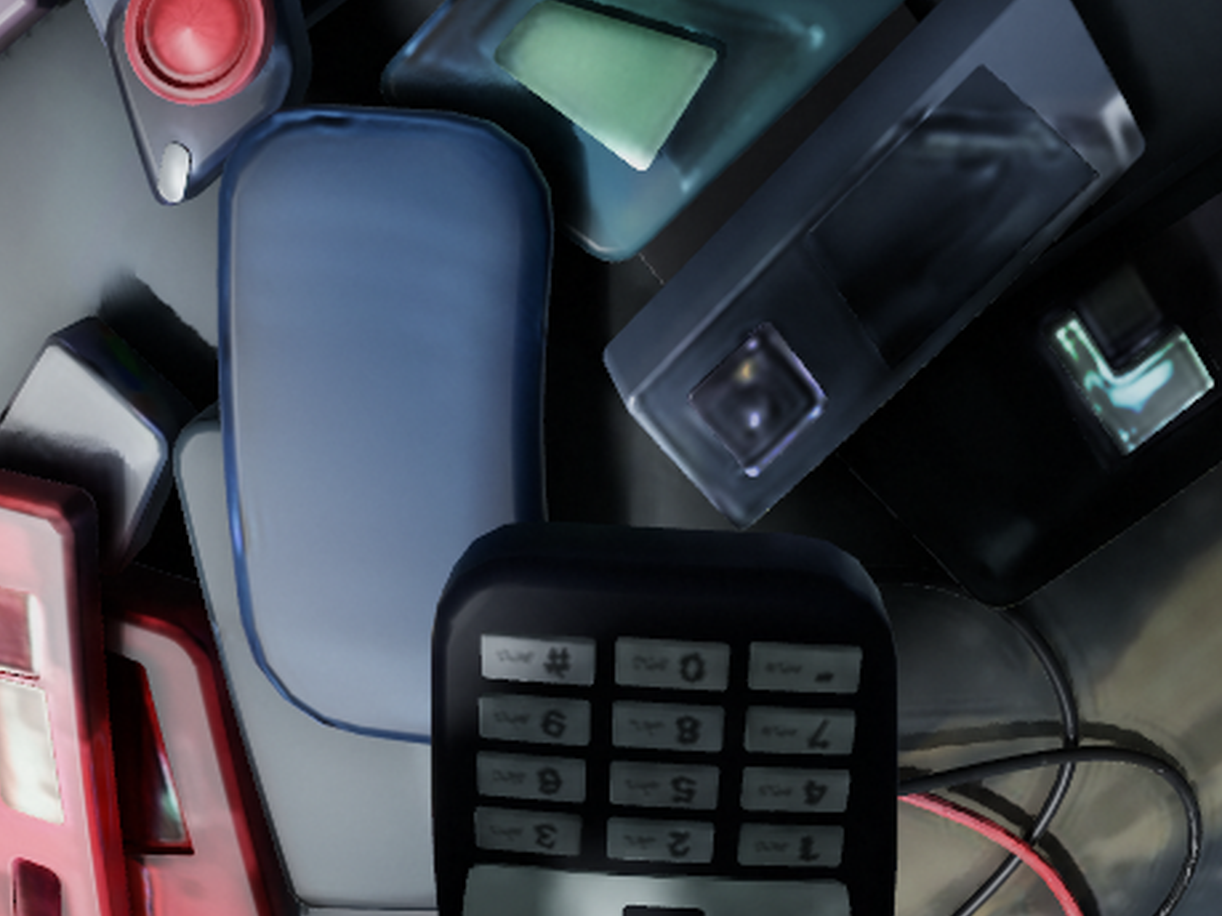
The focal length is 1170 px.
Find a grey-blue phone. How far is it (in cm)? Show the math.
Pixel: (789, 278)
Edge pixels: (665, 452), (1088, 29)
Size in the image = sqrt((1088 - 665)**2 + (452 - 29)**2) = 598 px
Actual size ~ 10.1 cm
Depth = focal length * actual size / size in the image = 1170 * 10.1 / 598 = 19.8 cm
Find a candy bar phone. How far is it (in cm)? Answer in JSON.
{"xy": [752, 805], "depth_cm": 12.3}
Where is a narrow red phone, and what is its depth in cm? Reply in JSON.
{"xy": [38, 882], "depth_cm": 21.1}
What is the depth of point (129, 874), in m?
0.23
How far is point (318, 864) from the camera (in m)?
0.23
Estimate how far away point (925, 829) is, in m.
0.25
